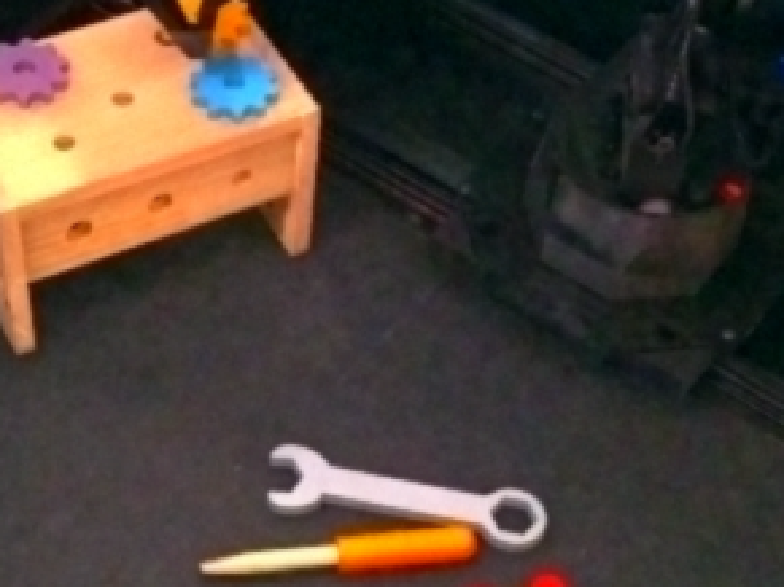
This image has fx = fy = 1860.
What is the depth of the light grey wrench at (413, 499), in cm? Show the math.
Actual size ≈ 14.2 cm
Edges: (302, 481), (546, 522)
Apparent size = √((546 − 302)² + (522 − 481)²) = 247 px
Depth = focal length × actual size ÷ apparent size = 1860 × 14.2 ÷ 247 = 106.9 cm
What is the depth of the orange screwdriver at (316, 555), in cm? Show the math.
Actual size ≈ 15.6 cm
Edges: (199, 567), (476, 541)
Apparent size = √((476 − 199)² + (567 − 541)²) = 278 px
Depth = focal length × actual size ÷ apparent size = 1860 × 15.6 ÷ 278 = 104.4 cm
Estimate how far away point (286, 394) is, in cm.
113.2
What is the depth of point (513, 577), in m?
1.05
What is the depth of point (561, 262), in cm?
114.5
